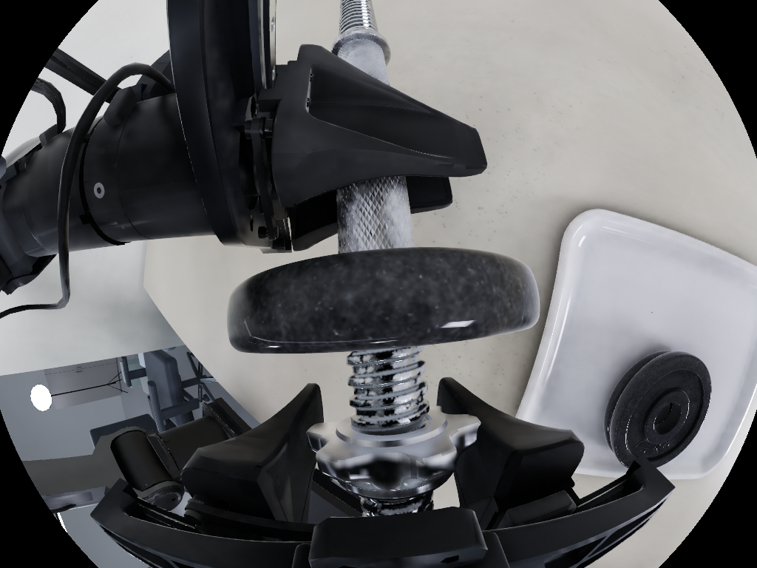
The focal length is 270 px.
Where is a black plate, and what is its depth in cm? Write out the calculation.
Location: (263, 319)
Endpoints: (377, 249), (386, 348)
Span in the image = √((386 - 377)² + (348 - 249)²) = 99 px
Physical span ≈ 1.5 cm
Depth = focal length × physical span / span in the image = 270 × 1.5 / 99 = 4.1 cm
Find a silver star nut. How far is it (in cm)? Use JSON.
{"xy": [433, 448], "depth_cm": 5.7}
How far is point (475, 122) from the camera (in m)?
0.18
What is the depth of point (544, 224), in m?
0.17
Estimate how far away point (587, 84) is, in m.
0.14
